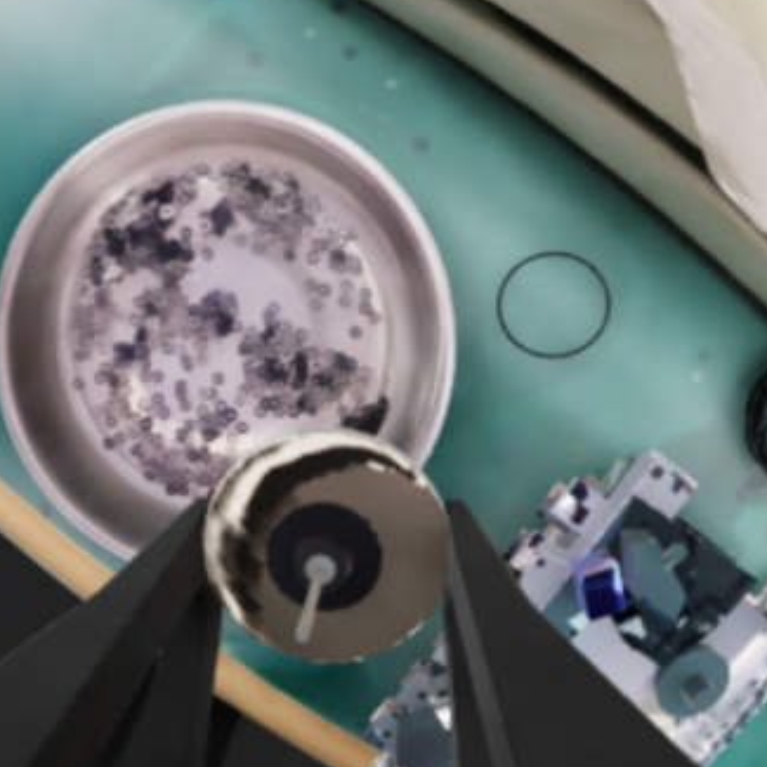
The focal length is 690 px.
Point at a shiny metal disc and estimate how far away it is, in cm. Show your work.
Pixel: (289, 529)
Edge pixels: (205, 545), (447, 545)
Span in pixels = 447 − 205 = 242 px
Physical span ≈ 3.8 cm
Depth = focal length × physical span / span in pixels = 690 × 3.8 / 242 = 10.8 cm
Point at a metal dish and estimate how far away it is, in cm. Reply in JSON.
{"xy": [41, 388], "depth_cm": 18.8}
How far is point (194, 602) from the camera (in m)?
0.105
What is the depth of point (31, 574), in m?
0.744
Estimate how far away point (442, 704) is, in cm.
15.7
